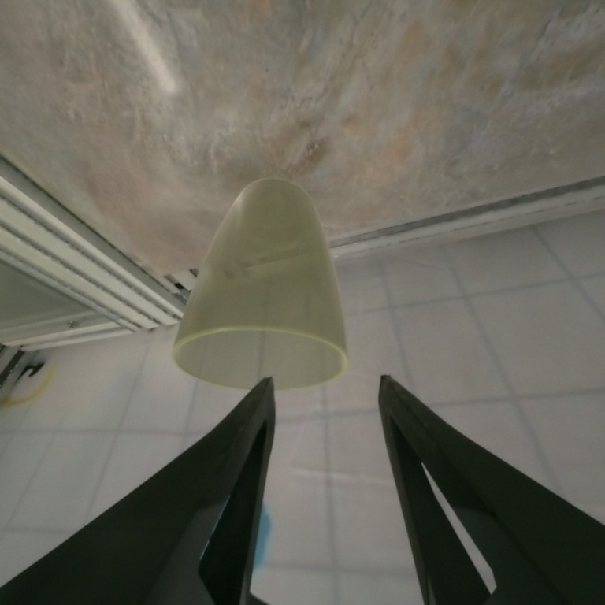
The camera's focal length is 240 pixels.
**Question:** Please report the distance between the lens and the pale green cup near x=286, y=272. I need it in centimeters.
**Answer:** 9.1cm

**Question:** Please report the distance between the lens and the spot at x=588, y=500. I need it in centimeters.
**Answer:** 13.3cm

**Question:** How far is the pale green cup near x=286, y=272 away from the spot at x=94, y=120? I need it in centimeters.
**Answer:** 13.4cm

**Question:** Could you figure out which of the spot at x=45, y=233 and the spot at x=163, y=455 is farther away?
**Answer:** the spot at x=163, y=455

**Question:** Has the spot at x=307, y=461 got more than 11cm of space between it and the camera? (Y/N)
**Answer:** Y

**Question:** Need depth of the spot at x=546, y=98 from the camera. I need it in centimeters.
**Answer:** 11.8cm

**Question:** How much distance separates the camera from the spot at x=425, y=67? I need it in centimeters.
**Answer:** 10.8cm

